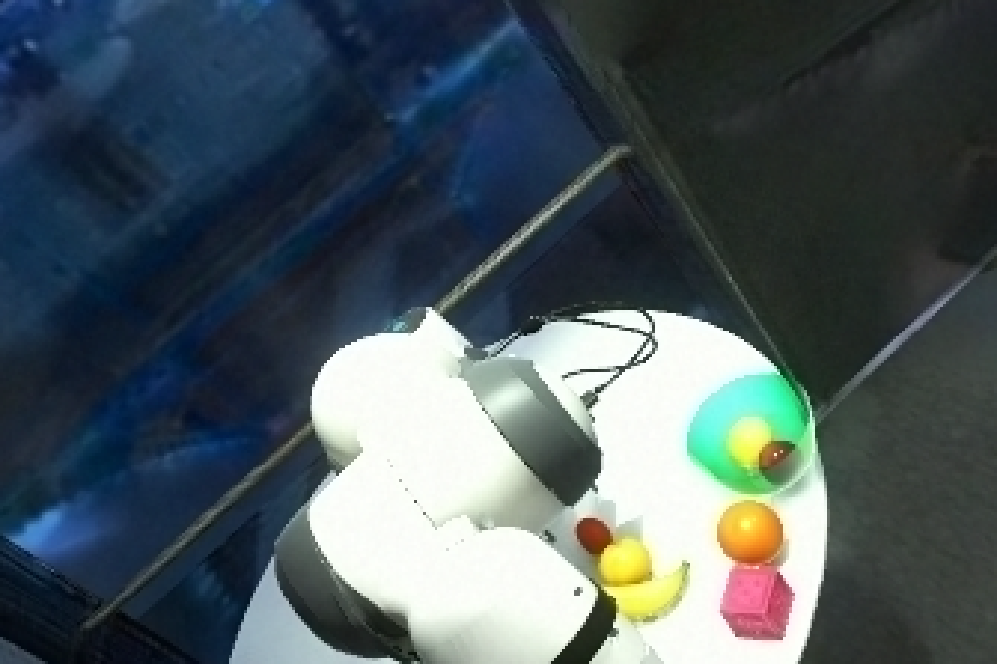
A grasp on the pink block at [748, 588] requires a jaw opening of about 76 millimeters.
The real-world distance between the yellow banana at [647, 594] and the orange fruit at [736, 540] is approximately 127 millimeters.
